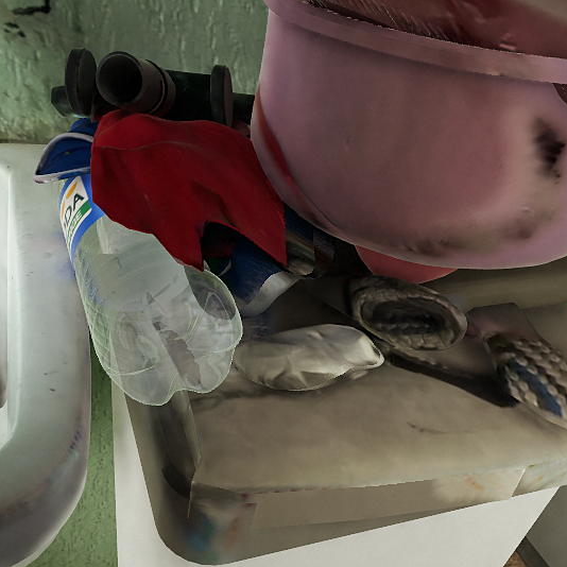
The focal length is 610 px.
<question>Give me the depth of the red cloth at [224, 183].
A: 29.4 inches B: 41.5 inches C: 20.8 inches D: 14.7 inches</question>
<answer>D: 14.7 inches</answer>
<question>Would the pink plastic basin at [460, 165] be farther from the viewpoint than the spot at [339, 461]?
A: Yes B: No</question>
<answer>B: No</answer>
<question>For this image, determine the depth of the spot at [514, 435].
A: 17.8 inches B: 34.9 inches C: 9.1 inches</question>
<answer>A: 17.8 inches</answer>
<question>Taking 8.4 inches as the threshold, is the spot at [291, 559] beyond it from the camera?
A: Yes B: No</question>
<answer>A: Yes</answer>
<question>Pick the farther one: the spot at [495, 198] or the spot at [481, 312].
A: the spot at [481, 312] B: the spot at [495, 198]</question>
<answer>A: the spot at [481, 312]</answer>
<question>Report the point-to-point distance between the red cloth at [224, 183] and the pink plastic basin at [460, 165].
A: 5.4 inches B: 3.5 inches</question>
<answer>A: 5.4 inches</answer>
